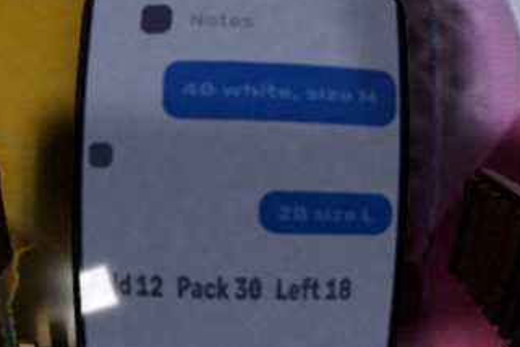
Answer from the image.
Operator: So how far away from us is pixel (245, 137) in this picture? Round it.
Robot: 9 cm
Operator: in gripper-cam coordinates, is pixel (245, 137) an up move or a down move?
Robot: up
